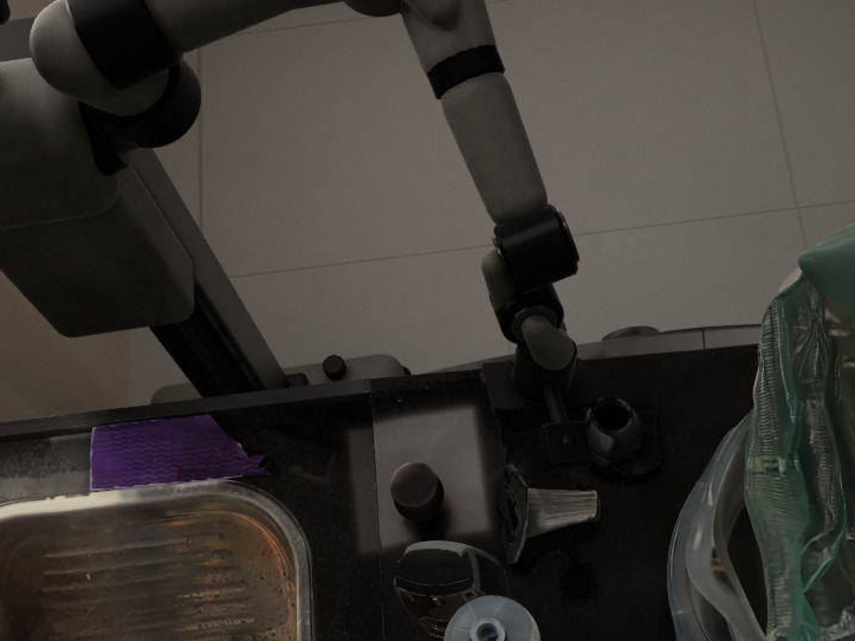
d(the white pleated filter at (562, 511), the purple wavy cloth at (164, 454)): 0.47 metres.
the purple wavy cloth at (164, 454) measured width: 0.08 metres.
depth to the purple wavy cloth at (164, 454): 1.43 metres.
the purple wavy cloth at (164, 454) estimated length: 0.18 metres.
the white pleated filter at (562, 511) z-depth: 1.33 metres.
